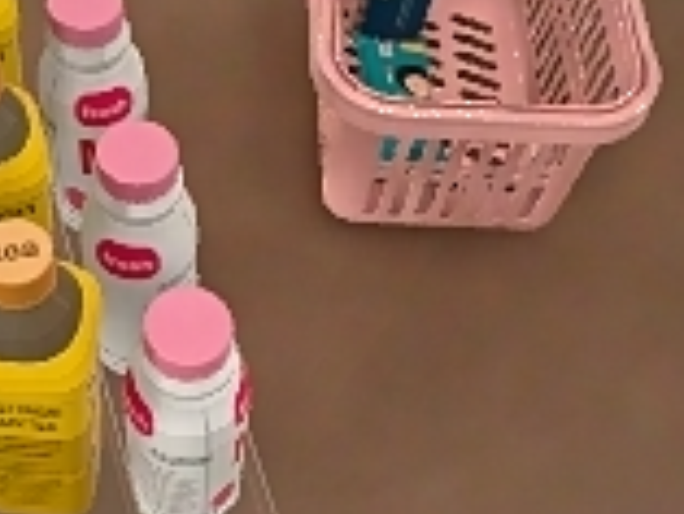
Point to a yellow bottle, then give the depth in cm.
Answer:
[41,415], 51.9 cm

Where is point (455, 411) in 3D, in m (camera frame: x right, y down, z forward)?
(0.068, 0.096, 0.802)

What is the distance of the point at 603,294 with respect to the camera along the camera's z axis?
2.841 feet

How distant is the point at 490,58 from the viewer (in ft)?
3.145

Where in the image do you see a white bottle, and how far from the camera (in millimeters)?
(202, 394), 552 millimeters

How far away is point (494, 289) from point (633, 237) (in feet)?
0.367

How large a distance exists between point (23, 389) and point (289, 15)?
1.746ft

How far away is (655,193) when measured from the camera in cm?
91.8

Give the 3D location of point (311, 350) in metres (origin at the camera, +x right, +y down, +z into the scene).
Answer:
(-0.021, 0.060, 0.810)

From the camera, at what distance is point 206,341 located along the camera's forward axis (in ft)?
1.767

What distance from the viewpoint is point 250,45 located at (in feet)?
3.084

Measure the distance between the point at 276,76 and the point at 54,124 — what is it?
0.275 m

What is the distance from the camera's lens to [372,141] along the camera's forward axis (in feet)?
2.533

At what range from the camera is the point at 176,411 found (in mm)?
563

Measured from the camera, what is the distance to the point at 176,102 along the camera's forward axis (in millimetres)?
901
